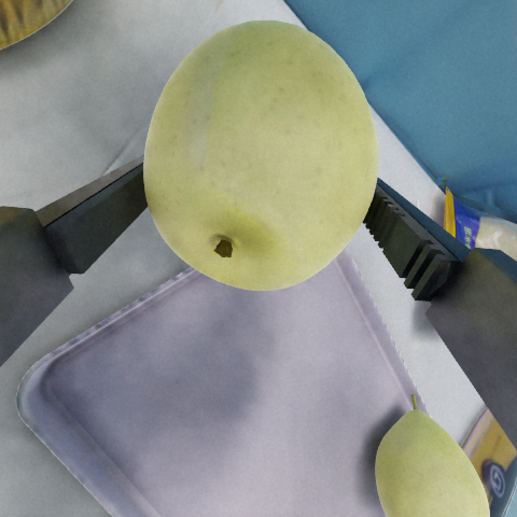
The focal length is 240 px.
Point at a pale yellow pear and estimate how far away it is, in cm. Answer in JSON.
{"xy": [297, 137], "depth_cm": 4.9}
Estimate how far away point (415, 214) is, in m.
0.067
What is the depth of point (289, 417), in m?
0.183
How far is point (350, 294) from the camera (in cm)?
21.9
